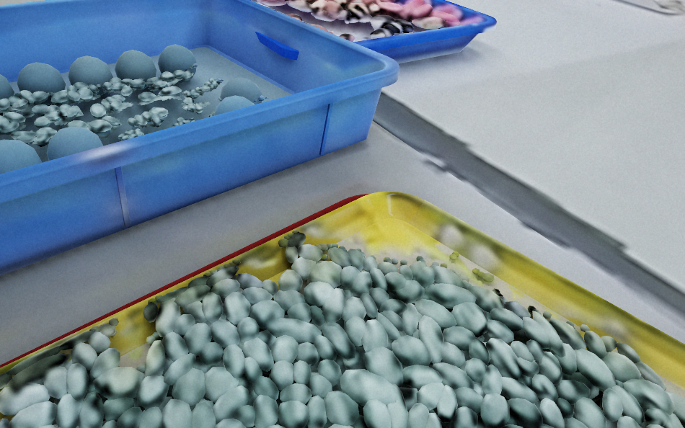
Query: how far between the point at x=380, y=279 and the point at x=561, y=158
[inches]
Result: 8.1 inches.
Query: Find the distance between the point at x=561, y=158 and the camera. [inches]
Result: 14.0 inches.
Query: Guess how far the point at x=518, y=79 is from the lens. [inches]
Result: 18.9 inches.
